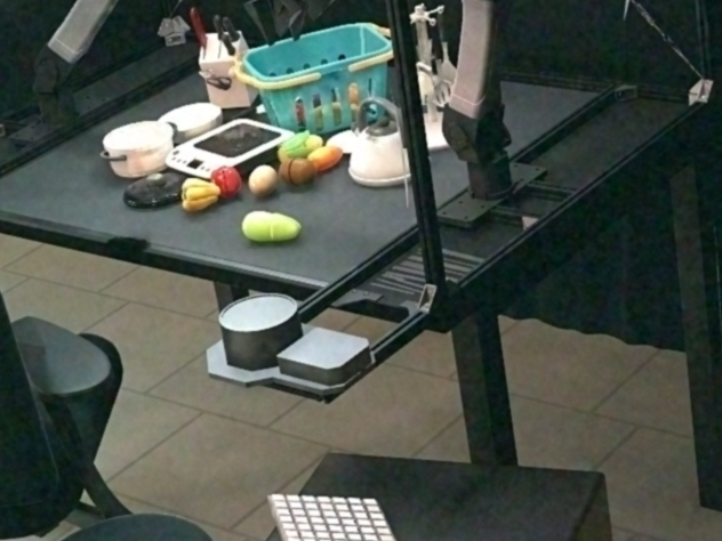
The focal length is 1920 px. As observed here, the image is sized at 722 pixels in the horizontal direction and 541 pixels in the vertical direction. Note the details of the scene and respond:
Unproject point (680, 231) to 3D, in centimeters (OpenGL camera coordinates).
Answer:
(52.6, 6.5, -316.1)

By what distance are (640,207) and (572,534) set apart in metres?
0.922

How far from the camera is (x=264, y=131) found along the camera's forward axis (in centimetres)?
316.7

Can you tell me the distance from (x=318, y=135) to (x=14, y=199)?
51.2cm

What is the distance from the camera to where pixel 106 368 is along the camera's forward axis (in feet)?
9.111

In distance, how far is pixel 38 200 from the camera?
3.145m

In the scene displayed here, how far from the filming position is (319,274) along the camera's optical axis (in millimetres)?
2733

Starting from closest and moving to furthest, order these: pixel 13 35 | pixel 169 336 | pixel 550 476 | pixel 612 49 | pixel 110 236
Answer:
pixel 550 476 < pixel 110 236 < pixel 612 49 < pixel 13 35 < pixel 169 336

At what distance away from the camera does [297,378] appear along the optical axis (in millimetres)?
2413

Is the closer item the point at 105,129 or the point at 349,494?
the point at 349,494

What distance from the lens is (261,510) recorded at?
11.873ft

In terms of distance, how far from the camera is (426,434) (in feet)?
12.381

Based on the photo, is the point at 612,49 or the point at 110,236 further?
the point at 612,49

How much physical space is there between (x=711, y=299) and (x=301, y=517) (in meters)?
0.947

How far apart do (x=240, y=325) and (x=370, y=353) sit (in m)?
0.169

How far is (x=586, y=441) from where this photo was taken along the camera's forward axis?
3.660 metres

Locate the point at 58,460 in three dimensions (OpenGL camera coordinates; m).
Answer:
(-0.440, -0.277, -2.811)
